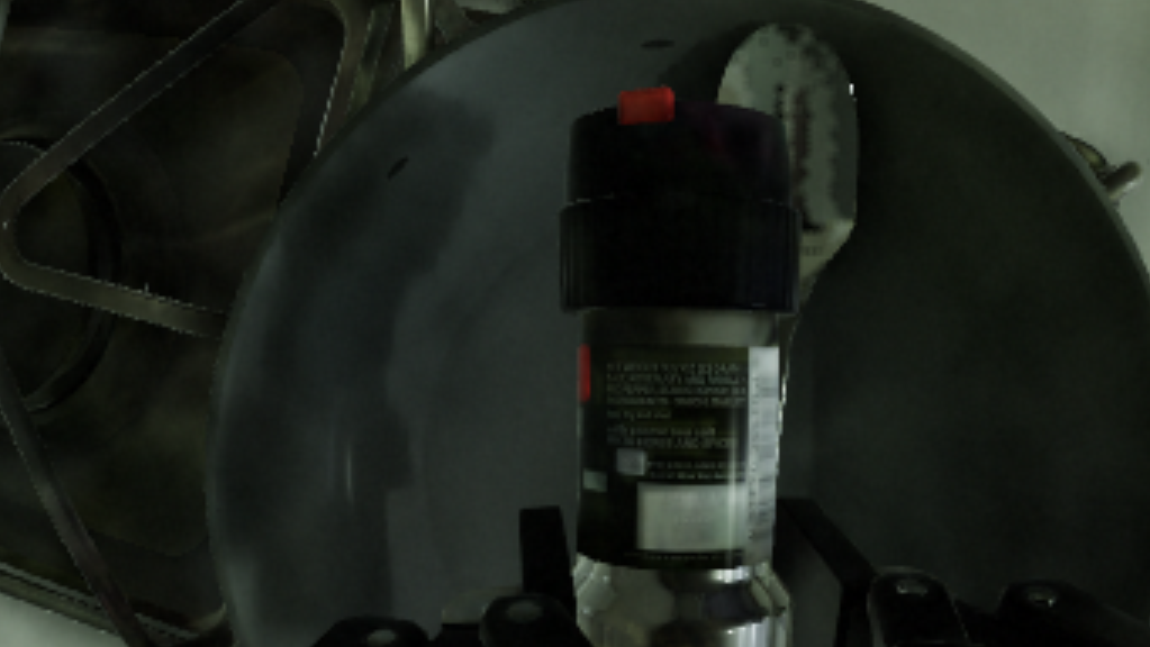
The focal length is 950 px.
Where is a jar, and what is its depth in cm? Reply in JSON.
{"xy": [652, 180], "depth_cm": 13.8}
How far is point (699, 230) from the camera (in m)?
0.136
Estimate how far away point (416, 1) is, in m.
0.171
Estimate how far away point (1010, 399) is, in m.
0.200
